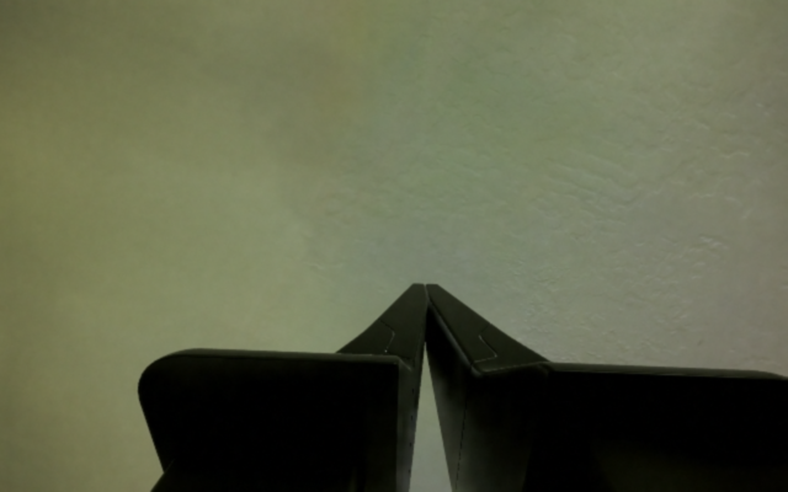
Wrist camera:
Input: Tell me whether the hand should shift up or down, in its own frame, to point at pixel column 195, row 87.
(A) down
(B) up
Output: B
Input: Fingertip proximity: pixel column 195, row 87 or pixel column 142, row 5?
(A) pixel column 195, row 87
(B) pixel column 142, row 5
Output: A
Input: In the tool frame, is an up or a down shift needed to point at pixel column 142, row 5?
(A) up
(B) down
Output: A
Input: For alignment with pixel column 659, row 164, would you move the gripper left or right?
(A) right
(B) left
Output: A
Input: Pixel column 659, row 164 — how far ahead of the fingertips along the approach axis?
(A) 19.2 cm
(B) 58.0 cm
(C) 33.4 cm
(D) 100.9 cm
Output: A
